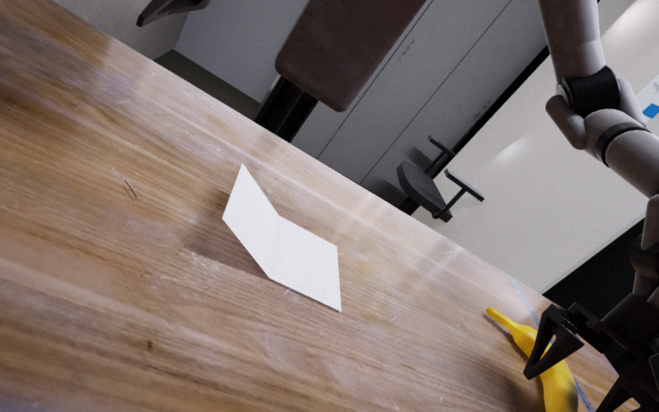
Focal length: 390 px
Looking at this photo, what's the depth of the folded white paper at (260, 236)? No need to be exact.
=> Around 36 cm
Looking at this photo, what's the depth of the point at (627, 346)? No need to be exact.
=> Around 39 cm
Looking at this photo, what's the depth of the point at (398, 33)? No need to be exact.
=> Around 69 cm
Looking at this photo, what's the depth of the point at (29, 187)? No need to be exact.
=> Around 27 cm
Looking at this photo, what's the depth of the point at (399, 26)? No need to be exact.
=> Around 68 cm
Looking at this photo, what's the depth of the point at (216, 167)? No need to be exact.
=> Around 43 cm
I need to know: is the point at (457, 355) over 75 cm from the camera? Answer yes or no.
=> No
